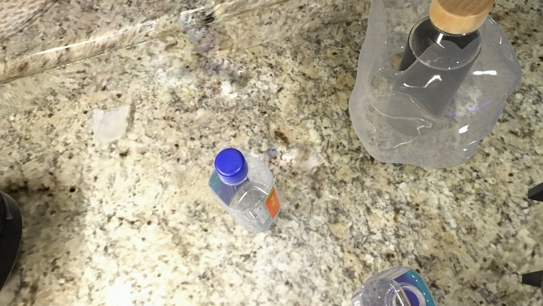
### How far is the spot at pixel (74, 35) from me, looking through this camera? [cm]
56.1 cm

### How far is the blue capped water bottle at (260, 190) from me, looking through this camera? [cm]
42.7 cm

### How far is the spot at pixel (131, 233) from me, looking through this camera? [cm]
56.5 cm

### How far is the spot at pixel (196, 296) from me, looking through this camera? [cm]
52.3 cm

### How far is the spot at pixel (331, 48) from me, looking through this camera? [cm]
64.2 cm

